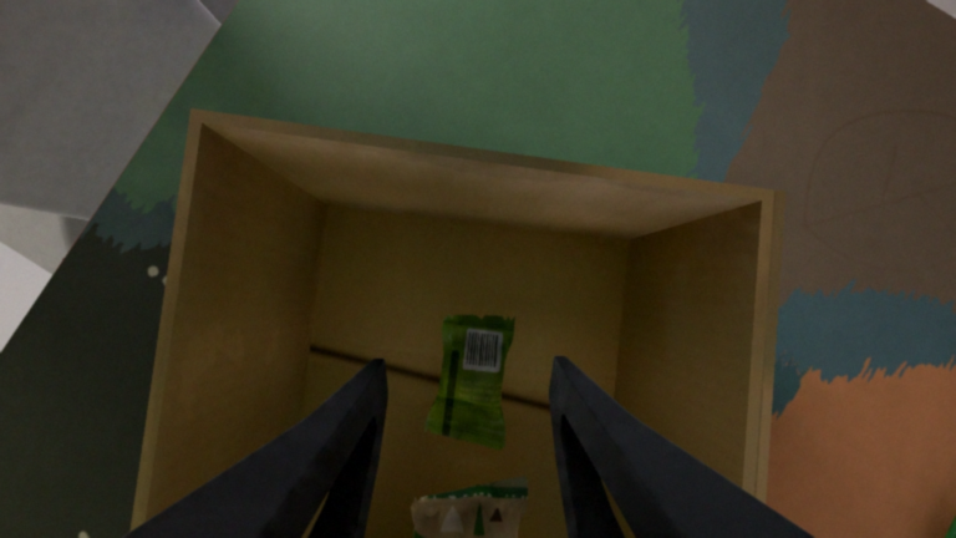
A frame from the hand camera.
required vertical TCP shift to the green candy packet located at (463, 406), wrist frame (centimetres):
6.2 down
axial distance tip to the green candy packet located at (463, 406) (centimetres):
4.6
pre-approach fingertip alignment for the spot at (197, 243) (centimetres):
6.5 to the left, 3.7 up
